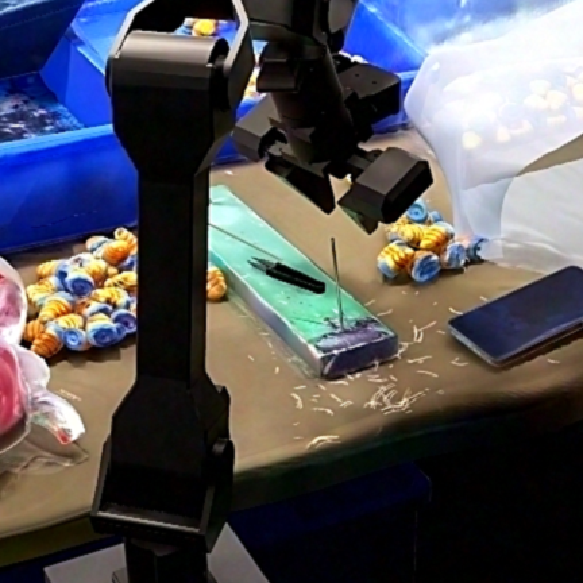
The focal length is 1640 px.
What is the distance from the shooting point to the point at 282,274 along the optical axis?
1.494m

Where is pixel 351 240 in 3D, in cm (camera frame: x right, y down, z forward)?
(5.9, -4.9, 160.5)

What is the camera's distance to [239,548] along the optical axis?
121.4 centimetres

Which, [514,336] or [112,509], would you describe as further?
[514,336]

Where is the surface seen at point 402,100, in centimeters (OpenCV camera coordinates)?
(12.3, -21.0, 180.7)

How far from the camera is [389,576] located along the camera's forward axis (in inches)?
57.61

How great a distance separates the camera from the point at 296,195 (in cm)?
169.1

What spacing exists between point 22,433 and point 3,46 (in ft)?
1.883

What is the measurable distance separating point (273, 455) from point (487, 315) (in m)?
0.258

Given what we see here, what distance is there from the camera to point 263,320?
4.850 ft

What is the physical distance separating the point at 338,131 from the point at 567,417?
1.056 feet

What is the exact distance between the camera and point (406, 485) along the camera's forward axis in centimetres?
145.4

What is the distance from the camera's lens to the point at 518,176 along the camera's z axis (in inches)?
67.49

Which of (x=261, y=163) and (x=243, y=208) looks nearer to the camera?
(x=243, y=208)

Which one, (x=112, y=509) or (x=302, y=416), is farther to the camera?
(x=302, y=416)

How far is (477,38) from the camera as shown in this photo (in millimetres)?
2006

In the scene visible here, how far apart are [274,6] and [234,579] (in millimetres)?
412

